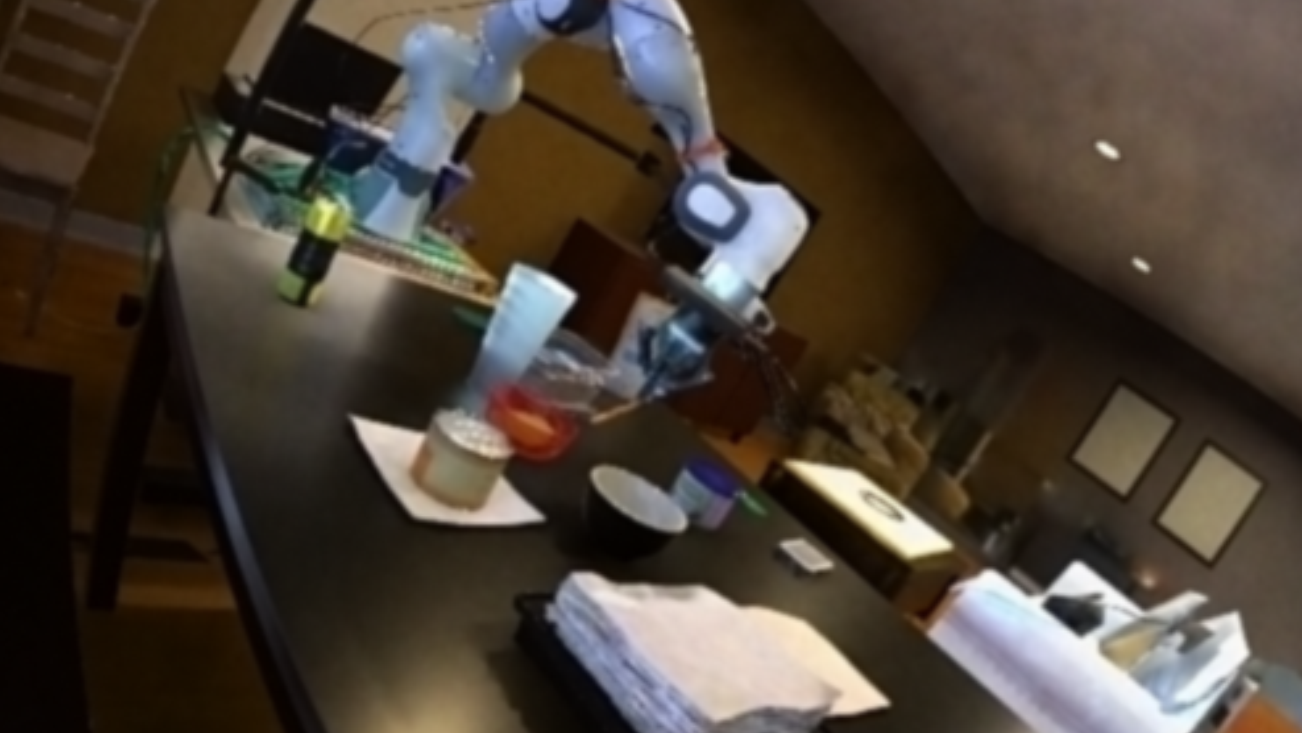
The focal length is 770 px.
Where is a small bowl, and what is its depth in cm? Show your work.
Pixel: (612, 515)
Opposite edges: (585, 497), (671, 541)
Size in pixels = √((671 − 585)² + (541 − 497)²) = 97 px
Actual size ≈ 9.9 cm
Distance from the camera = focal length × actual size / size in pixels = 770 × 9.9 / 97 = 78.6 cm
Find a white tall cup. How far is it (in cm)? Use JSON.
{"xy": [533, 304], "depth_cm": 93.2}
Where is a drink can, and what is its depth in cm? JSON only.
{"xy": [317, 235], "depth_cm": 82.9}
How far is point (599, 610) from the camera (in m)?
0.535
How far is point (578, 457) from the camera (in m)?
0.993
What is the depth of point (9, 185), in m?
1.215
